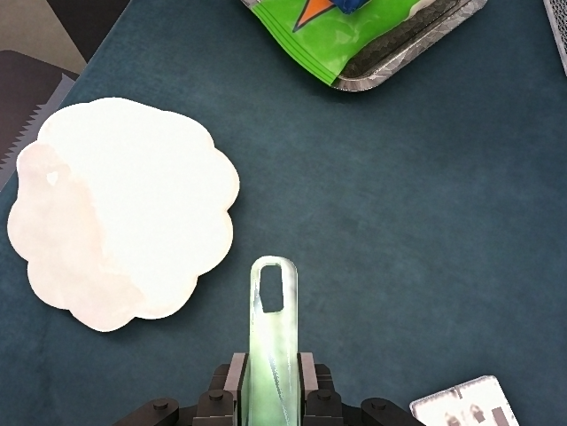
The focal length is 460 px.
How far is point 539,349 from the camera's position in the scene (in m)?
0.319

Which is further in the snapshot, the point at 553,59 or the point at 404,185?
the point at 553,59

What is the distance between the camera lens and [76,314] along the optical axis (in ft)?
0.973

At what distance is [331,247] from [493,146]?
154 millimetres

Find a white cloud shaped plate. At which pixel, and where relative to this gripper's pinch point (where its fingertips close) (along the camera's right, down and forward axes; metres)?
(75, 221), offset (-0.140, -0.067, 0.121)

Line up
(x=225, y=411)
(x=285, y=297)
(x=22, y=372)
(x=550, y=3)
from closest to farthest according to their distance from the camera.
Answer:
(x=225, y=411) → (x=285, y=297) → (x=22, y=372) → (x=550, y=3)

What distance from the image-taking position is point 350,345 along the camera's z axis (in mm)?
320

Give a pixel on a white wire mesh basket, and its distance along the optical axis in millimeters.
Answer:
(564, 58), 390 millimeters

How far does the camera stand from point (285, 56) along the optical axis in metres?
0.397

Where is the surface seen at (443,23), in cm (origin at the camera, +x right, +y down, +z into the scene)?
(13.3, -15.7, 38.5)

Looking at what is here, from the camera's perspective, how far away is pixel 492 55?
39.6cm

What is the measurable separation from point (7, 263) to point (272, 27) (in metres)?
0.271

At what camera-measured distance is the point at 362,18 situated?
0.358m

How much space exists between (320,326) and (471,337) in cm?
10.5

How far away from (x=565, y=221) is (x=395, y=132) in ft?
0.468

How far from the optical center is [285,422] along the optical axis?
0.197m

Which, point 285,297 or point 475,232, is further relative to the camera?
point 475,232

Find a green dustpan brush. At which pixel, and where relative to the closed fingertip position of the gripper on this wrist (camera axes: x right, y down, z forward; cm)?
(270,362), offset (-0.1, -0.7, 0.2)

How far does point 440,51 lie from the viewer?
15.66 inches

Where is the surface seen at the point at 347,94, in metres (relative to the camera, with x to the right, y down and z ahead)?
(0.053, -0.098, 0.384)
